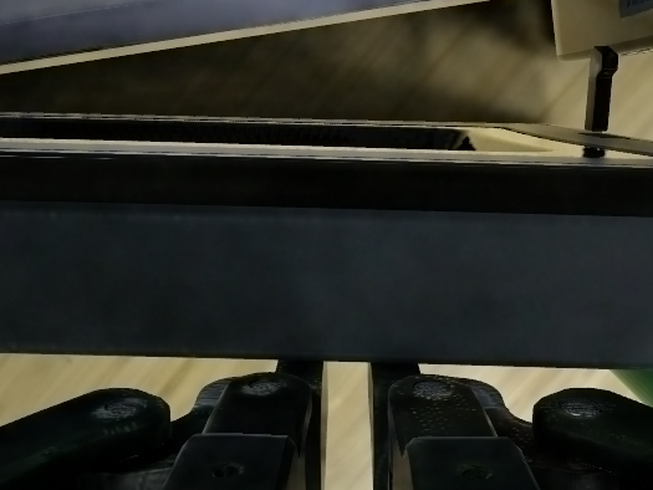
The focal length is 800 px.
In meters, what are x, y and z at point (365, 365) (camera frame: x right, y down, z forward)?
(0.019, 0.058, 0.388)

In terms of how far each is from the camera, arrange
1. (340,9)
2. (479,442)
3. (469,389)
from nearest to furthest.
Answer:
1. (479,442)
2. (469,389)
3. (340,9)

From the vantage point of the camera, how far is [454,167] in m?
0.117

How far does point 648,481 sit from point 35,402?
360 mm

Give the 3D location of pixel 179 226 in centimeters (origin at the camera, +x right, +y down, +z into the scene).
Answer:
(-2.2, -0.3, 11.9)

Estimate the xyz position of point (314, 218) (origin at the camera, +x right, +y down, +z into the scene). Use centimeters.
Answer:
(-0.2, -0.4, 11.8)

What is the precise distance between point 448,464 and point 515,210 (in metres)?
0.050

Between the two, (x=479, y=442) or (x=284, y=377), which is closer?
(x=479, y=442)

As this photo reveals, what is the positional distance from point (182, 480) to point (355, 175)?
5.6 centimetres

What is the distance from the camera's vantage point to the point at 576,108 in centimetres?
36.5

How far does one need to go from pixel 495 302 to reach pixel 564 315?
0.035ft

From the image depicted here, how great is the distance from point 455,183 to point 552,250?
0.018 m

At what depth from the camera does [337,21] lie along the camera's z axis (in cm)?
33.7

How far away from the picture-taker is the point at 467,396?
103 millimetres

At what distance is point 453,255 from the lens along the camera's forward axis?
0.390ft

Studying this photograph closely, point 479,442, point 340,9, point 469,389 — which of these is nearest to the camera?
point 479,442

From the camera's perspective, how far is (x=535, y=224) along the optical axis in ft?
0.386

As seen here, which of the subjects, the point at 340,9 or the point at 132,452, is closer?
the point at 132,452

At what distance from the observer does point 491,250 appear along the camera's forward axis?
0.389 ft

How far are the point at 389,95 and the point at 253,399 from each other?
0.281 m

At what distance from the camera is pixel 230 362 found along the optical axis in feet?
1.279

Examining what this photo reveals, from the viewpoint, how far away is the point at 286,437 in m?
0.084

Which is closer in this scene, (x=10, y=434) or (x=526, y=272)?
(x=10, y=434)
